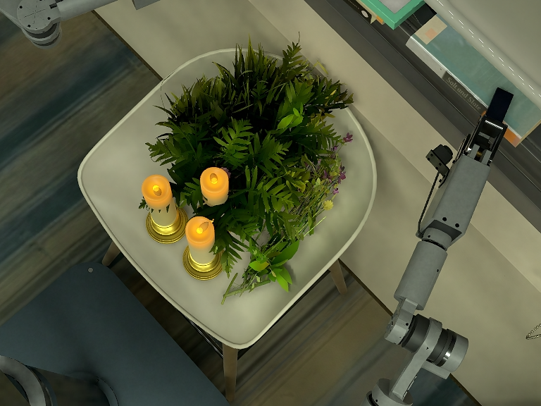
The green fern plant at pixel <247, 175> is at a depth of 1.17 m.
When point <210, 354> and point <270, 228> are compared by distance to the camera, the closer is point <270, 228>.
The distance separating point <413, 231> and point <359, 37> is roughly 0.41 m.
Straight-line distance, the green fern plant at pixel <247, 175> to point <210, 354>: 0.95 m.
